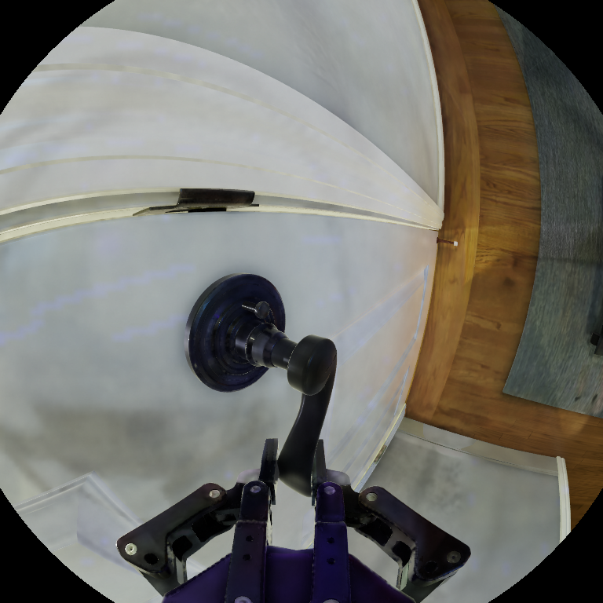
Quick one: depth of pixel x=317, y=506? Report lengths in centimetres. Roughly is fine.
8
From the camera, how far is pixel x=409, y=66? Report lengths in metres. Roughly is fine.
0.31
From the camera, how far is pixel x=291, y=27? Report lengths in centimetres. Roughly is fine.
9
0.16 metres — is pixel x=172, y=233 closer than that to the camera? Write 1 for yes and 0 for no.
1
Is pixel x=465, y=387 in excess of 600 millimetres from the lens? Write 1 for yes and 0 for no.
1
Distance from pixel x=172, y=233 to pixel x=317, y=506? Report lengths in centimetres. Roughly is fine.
13
